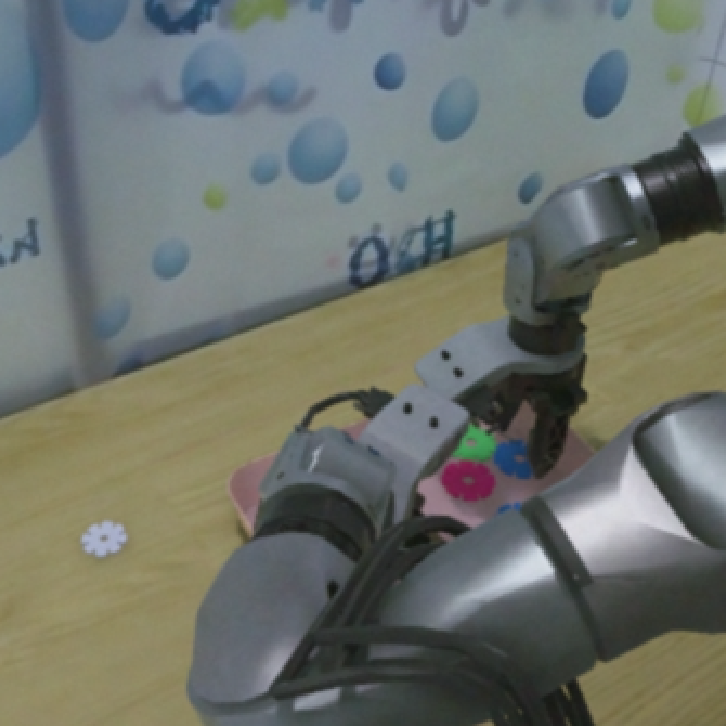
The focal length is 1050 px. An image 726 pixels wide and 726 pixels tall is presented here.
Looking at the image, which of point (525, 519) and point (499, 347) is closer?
point (525, 519)

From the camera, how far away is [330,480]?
1.635 ft

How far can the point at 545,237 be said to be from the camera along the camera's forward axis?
2.141ft

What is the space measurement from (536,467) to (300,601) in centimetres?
40.0

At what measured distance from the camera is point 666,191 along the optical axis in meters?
0.627

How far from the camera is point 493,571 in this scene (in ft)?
1.260

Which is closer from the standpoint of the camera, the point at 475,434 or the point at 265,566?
the point at 265,566

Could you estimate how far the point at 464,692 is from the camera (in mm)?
356

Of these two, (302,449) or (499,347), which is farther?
(499,347)

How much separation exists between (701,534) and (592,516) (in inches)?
1.54

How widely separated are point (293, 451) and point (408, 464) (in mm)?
131

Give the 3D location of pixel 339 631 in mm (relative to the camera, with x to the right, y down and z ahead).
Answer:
(-8, 95, 374)

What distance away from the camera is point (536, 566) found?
381mm

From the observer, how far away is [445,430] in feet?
2.151

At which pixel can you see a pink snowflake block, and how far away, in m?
(454, 475), 0.816 m

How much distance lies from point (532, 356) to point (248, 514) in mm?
240

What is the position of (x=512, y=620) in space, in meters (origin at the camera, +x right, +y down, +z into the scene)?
(0.053, 0.091, 0.377)

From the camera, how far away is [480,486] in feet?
2.653
